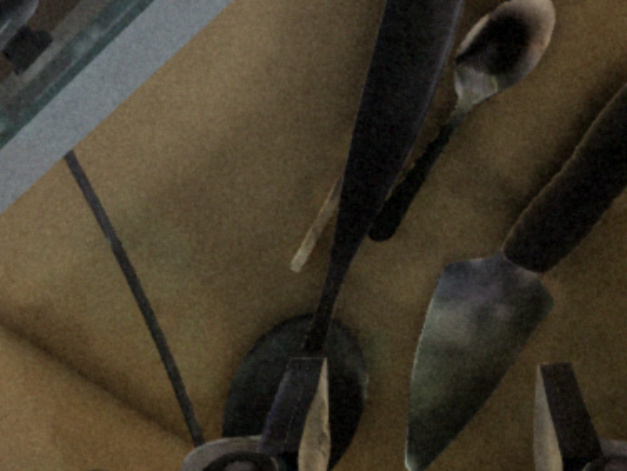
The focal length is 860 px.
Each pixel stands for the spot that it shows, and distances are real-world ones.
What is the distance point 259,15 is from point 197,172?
0.080 metres

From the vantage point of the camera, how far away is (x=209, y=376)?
46.2cm

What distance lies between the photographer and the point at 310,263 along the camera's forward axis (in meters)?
0.407

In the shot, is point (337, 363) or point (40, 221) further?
point (337, 363)

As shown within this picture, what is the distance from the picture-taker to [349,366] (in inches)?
17.26

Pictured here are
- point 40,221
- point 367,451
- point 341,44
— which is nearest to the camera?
point 341,44

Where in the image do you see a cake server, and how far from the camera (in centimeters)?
(461,339), 40.7 centimeters

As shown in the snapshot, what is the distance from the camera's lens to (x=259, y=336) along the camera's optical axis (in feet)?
1.445

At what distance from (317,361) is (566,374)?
4.7 centimetres

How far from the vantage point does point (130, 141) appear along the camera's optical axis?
1.239ft

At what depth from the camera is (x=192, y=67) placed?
35.3 centimetres

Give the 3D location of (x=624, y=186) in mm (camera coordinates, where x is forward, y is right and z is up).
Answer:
(331, 125, 20)

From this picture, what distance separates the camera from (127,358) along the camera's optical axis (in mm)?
460

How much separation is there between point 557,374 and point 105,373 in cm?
35.1

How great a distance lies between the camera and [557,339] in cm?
42.0

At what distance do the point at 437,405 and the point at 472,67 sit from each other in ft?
0.559

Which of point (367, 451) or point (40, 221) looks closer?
point (40, 221)

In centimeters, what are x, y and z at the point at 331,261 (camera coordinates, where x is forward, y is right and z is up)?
(36.5, 0.8, -1.1)
